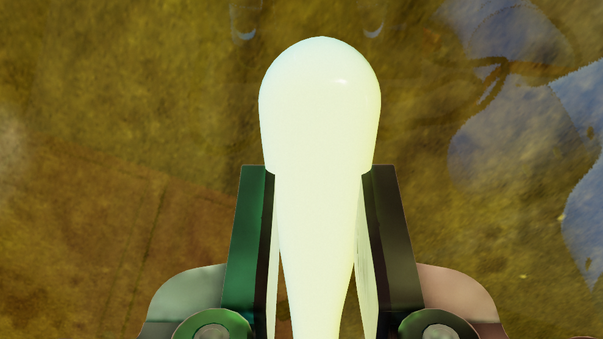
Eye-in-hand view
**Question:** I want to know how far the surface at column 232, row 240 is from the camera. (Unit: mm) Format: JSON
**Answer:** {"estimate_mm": 94}

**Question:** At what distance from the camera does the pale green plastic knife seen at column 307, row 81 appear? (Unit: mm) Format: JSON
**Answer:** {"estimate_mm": 94}

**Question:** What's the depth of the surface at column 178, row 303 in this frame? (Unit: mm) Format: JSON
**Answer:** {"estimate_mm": 87}

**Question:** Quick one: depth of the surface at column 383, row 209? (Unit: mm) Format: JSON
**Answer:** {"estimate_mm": 100}

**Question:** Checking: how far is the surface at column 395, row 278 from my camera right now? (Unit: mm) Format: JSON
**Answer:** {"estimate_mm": 87}

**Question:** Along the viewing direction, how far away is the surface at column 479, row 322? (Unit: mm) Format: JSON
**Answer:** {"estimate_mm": 84}

